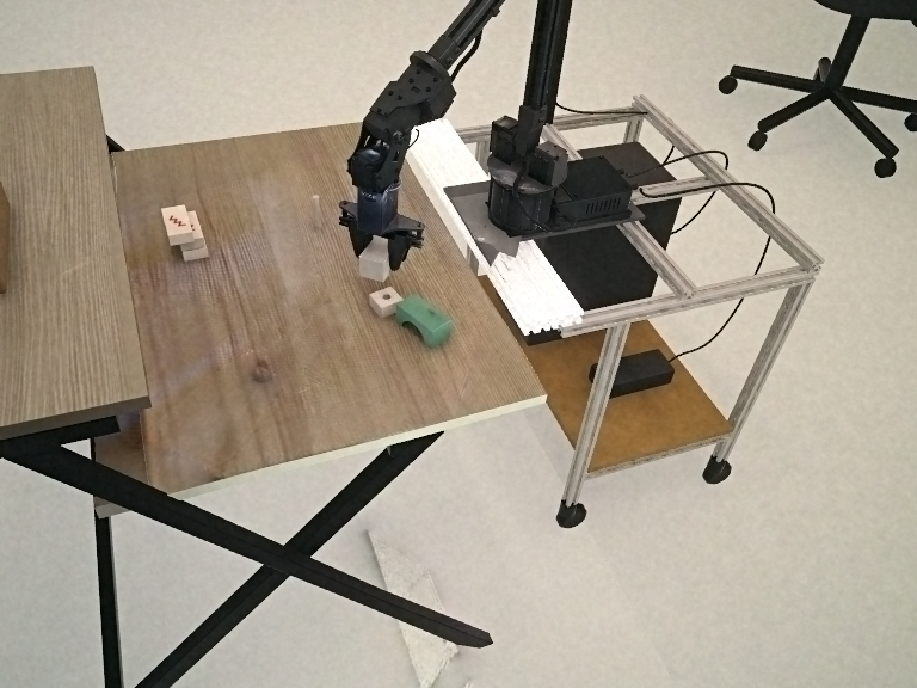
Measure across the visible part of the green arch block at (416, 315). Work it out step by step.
Real size ≈ 6.9 cm
Opposite edges: (399, 302), (447, 339)
Apparent size = √((447 − 399)² + (339 − 302)²) = 61 px
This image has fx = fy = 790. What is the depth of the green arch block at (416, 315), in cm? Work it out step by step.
Depth = focal length × real size ÷ apparent size = 790 × 6.9 ÷ 61 = 89.4 cm
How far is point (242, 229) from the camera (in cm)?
103.7
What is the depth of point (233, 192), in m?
1.096
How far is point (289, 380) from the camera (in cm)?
85.1
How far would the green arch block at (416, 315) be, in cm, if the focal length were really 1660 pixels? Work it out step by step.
Depth = focal length × real size ÷ apparent size = 1660 × 6.9 ÷ 61 = 187.8 cm
